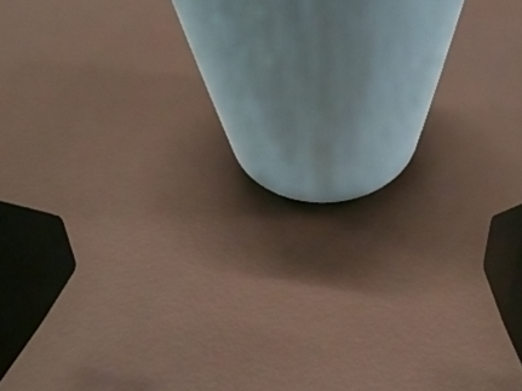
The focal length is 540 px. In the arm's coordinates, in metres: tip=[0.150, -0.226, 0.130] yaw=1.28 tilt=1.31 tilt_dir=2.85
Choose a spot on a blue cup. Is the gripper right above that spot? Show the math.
Blue cup: pixel (275, 6)
Spot straight below the gripper: (292, 341)
Error right in the image ≈ -0.001 m
Error up in the image ≈ 0.030 m
Image right, in the arm's axes = (cos(yaw), sin(yaw)) = (cos(1.28), sin(1.28)) = (0.287, 0.958)
Image up, in the arm's axes = (-sin(yaw), cos(yaw)) = (-0.958, 0.287)
Move = error right · image right + error up · image up = -0.001 · (0.287, 0.958) + 0.030 · (-0.958, 0.287) = (-0.029, 0.008) m
Target = tip + move = (0.150, -0.226) + (-0.029, 0.008) = (0.121, -0.218) m
Distance to move = √((-0.029)² + 0.008²) = 0.030 m
Lined up (within 0.02 m)? 0.030 ≥ 0.02, so no
